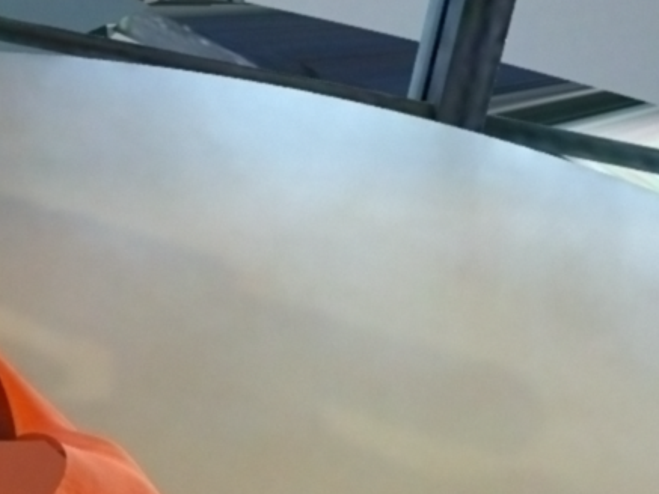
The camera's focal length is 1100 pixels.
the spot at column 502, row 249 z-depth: 63 cm
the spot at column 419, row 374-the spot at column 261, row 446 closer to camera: the spot at column 261, row 446
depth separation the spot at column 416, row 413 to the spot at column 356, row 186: 23 cm
